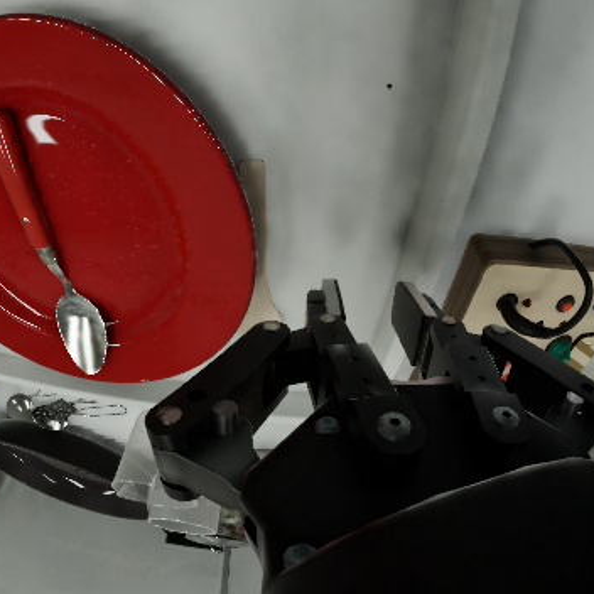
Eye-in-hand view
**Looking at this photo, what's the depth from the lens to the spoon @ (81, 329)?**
The camera's distance to the spoon @ (81, 329) comes out to 24.5 centimeters.

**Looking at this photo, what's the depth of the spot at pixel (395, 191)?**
The camera's distance to the spot at pixel (395, 191) comes out to 18.1 centimeters.

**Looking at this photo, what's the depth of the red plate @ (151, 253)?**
The camera's distance to the red plate @ (151, 253) comes out to 20.6 centimeters.

